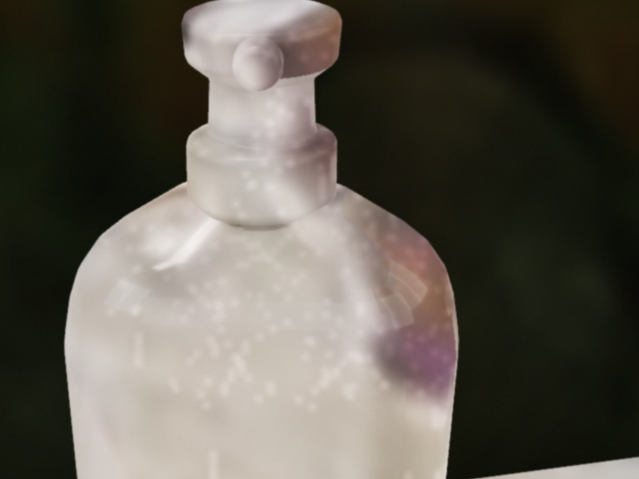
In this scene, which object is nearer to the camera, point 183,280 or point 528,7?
point 183,280

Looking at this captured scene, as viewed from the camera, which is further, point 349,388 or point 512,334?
point 512,334

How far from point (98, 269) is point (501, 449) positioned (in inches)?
8.00

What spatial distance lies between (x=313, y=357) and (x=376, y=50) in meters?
0.14

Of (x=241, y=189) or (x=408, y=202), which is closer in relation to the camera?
(x=241, y=189)

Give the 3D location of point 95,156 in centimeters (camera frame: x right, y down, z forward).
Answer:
(-6.2, -2.3, 57.6)

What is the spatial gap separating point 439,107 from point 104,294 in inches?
6.14

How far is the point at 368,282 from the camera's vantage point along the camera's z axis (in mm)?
472

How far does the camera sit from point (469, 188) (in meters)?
0.61

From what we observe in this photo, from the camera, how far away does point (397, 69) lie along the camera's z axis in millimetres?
593

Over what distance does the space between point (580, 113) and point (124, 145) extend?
0.14 m

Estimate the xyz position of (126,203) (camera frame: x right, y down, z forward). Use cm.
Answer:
(-5.4, -1.0, 58.3)

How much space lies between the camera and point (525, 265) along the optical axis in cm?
62.6

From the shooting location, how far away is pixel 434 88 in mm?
598

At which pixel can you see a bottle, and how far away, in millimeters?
(327, 295), 469 millimeters

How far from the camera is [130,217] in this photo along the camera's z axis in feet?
1.62

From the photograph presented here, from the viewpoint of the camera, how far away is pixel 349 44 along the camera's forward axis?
0.59m

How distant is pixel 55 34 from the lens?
56.1 cm
